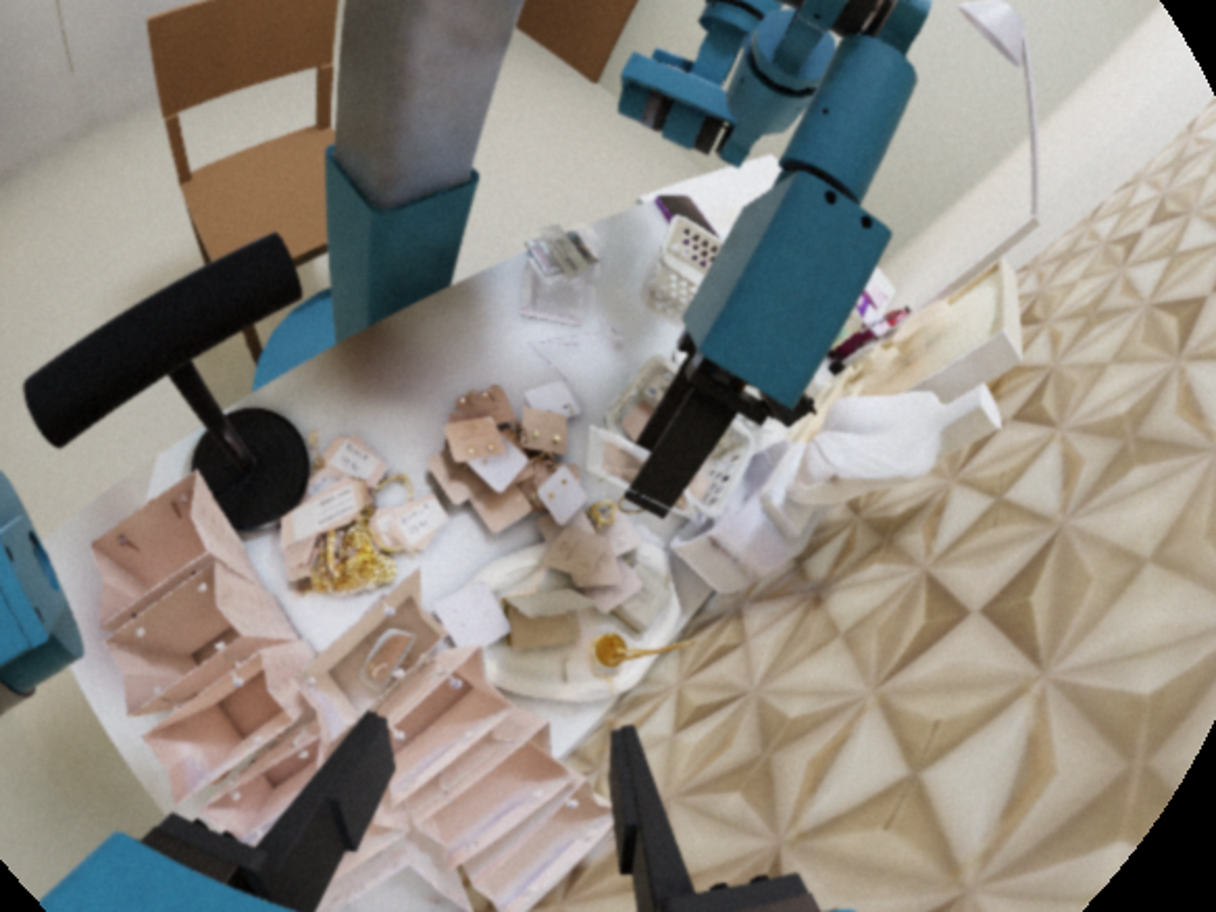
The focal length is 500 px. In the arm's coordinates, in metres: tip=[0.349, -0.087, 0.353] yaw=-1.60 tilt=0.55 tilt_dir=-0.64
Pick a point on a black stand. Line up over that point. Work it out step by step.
Black stand: at (252, 448)
Where the gripper would land: (426, 672)
Offset right in the image ~ -0.178 m
Offset up in the image ~ 0.176 m
Image right, in the arm's axes = (cos(yaw), sin(yaw)) = (cos(-1.60), sin(-1.60)) = (-0.029, -1.000)
Image up, in the arm's axes = (-sin(yaw), cos(yaw)) = (1.000, -0.029)
Move = offset right * image right + offset up * image up = -0.178 * (-0.029, -1.000) + 0.176 * (1.000, -0.029) = (0.181, 0.173) m
Goal = tip + move = (0.349, -0.087) + (0.181, 0.173) = (0.530, 0.086) m
Length of the move = sqrt(0.181**2 + 0.173**2) = 0.250 m
Lined up to begin with (within 0.02 m)? 0.250 >= 0.02, so no
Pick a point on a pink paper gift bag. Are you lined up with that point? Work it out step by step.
Pink paper gift bag: at (361, 642)
Where the gripper would land: (426, 672)
Offset right in the image ~ -0.058 m
Offset up in the image ~ 0.020 m
Image right, in the arm's axes = (cos(yaw), sin(yaw)) = (cos(-1.60), sin(-1.60)) = (-0.029, -1.000)
Image up, in the arm's axes = (-sin(yaw), cos(yaw)) = (1.000, -0.029)
Move = offset right * image right + offset up * image up = -0.058 * (-0.029, -1.000) + 0.020 * (1.000, -0.029) = (0.022, 0.057) m
Goal = tip + move = (0.349, -0.087) + (0.022, 0.057) = (0.371, -0.030) m
Length of the move = sqrt(0.022**2 + 0.057**2) = 0.061 m
Lined up (within 0.02 m)? 0.061 >= 0.02, so no
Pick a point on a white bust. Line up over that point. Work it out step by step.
White bust: at (931, 429)
Where the gripper would land: (426, 672)
Offset right in the image ~ 0.304 m
Offset up in the image ~ 0.154 m
Image right, in the arm's axes = (cos(yaw), sin(yaw)) = (cos(-1.60), sin(-1.60)) = (-0.029, -1.000)
Image up, in the arm's axes = (-sin(yaw), cos(yaw)) = (1.000, -0.029)
Move = offset right * image right + offset up * image up = 0.304 * (-0.029, -1.000) + 0.154 * (1.000, -0.029) = (0.145, -0.308) m
Goal = tip + move = (0.349, -0.087) + (0.145, -0.308) = (0.494, -0.395) m
Length of the move = sqrt(0.145**2 + (-0.308)**2) = 0.340 m
Lined up to begin with (within 0.02 m)? 0.340 >= 0.02, so no
